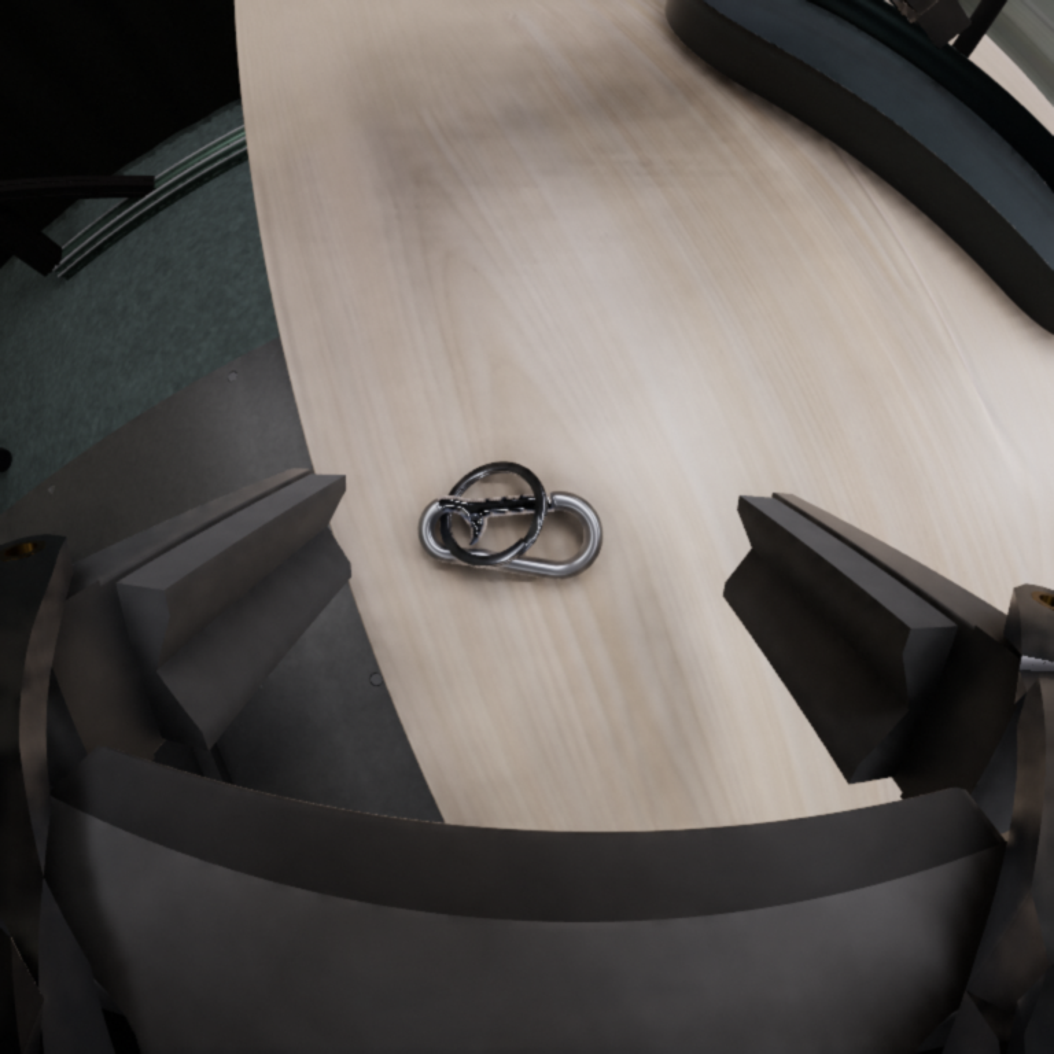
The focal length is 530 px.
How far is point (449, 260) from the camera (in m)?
0.156
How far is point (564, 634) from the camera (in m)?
0.142
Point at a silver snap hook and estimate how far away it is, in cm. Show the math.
Position in the image: (504, 559)
Endpoints: (428, 504), (602, 532)
Size in the image = √((602 - 428)² + (532 - 504)²) = 176 px
True size ≈ 4.6 cm
Depth = focal length × true size / size in the image = 530 × 4.6 / 176 = 13.9 cm
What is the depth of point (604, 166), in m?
0.160
